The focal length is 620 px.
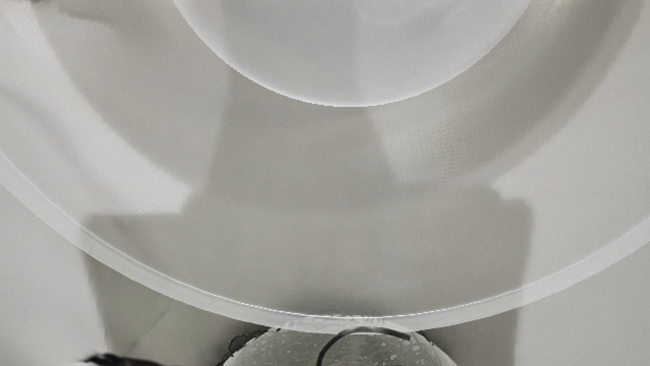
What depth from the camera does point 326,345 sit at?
9.7 cm

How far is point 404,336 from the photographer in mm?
95

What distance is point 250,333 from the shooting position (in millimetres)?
157

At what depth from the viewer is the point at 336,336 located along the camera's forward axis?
0.096 m

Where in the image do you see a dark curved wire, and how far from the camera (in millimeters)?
[349,331], 95 millimeters

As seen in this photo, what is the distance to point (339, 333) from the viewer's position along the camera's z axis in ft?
0.314

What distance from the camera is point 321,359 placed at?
98 mm

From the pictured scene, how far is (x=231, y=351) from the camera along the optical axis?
0.160 meters
